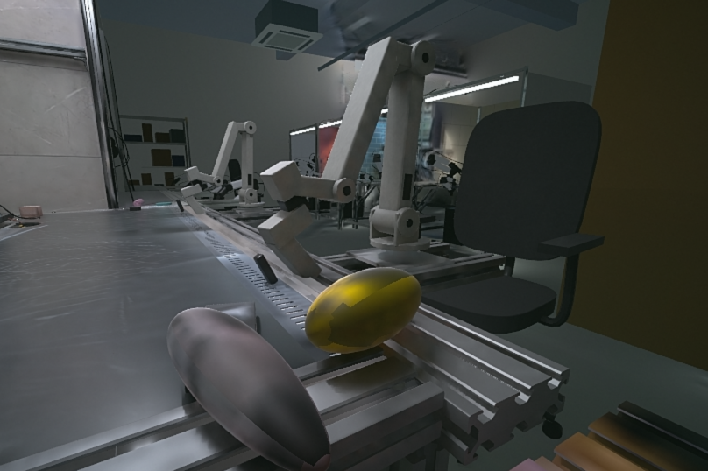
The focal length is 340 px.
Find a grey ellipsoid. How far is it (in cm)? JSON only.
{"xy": [204, 351], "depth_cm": 15.5}
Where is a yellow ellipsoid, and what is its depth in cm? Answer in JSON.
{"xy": [346, 319], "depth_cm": 17.6}
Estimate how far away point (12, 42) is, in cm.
92.8
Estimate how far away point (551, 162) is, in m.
1.18
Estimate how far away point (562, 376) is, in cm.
20.3
